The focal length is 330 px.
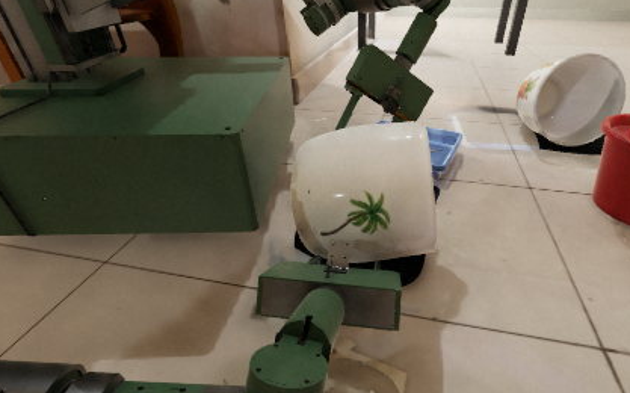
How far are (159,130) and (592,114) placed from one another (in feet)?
3.70

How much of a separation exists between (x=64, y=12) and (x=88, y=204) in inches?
12.89

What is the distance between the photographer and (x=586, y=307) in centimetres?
46.4

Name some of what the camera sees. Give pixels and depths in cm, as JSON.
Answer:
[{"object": "white pot", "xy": [366, 192], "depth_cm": 43.2}, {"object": "red bucket", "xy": [624, 165], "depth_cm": 55.0}, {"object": "blue plastic tray", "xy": [447, 145], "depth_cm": 89.3}]

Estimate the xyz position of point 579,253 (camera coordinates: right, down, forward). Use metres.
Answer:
(0.495, 0.105, 0.550)

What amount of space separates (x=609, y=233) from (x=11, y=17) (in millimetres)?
1188

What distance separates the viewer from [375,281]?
1.183ft

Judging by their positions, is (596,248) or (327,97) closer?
(596,248)

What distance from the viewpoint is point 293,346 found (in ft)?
0.80

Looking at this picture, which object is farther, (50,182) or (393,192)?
(50,182)

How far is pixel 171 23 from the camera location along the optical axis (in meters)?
1.12

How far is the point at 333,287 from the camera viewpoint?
1.147 feet

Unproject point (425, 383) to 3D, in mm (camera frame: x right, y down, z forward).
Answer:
(145, 235, 414)

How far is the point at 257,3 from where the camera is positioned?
1.11 metres

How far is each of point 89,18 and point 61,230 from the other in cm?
38.5

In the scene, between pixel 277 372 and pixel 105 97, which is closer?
pixel 277 372

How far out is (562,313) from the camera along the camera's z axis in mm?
462

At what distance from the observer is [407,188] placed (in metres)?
0.42
